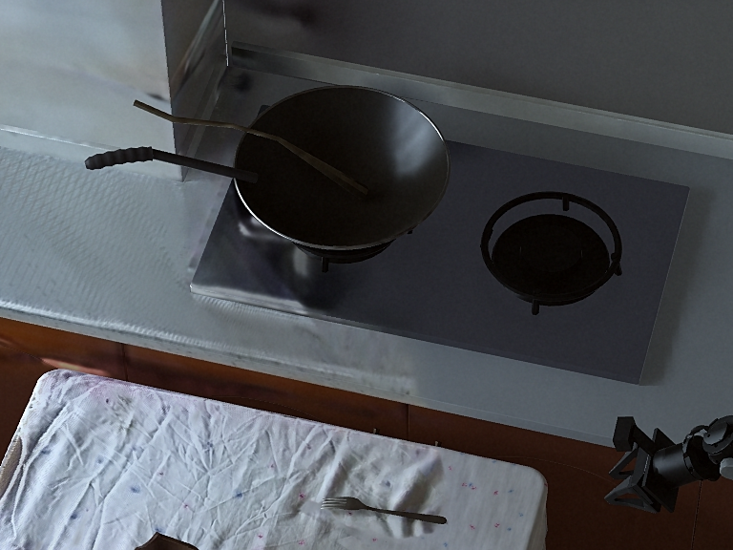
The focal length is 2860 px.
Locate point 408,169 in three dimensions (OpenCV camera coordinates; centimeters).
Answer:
(6.6, -16.8, 455.8)

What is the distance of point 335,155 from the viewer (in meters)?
4.593

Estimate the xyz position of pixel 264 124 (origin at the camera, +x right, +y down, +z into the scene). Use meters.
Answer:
(-0.162, -0.239, 4.554)

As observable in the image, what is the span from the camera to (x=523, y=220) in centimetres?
456.9

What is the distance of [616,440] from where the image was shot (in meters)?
3.910

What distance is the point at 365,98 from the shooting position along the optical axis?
180.62 inches

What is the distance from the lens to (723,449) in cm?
385.2

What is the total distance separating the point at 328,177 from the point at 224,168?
0.170 metres

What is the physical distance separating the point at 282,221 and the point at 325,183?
0.393ft

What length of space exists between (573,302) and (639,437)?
577 mm

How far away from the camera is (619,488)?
13.042 ft

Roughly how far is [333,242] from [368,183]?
148mm

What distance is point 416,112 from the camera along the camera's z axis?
455.5 centimetres

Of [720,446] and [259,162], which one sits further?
[259,162]

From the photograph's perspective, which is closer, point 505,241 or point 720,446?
point 720,446

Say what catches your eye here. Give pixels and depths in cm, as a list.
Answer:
- wok [297, 161]: 457.8 cm
- silver fork [354, 505]: 429.7 cm

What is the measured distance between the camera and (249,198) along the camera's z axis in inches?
175.66

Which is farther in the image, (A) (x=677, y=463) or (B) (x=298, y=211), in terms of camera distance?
(B) (x=298, y=211)
